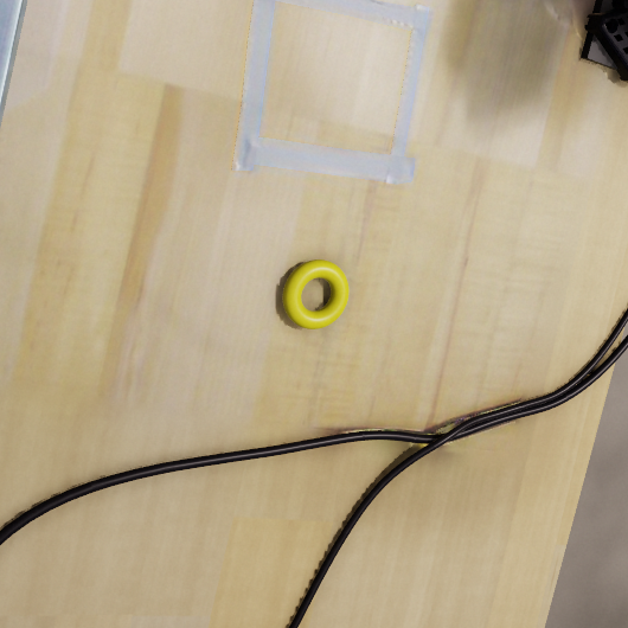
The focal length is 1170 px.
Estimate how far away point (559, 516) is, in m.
0.794
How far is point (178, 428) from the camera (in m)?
0.633
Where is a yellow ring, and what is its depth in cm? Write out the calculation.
Position in the image: (319, 269)
Endpoints: (290, 319), (341, 269)
Size in the image = sqrt((341 - 290)^2 + (319 - 269)^2) = 71 px
True size ≈ 4.0 cm
Distance = focal length * true size / size in the image = 1170 * 4.0 / 71 = 65.9 cm
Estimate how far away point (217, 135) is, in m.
0.620
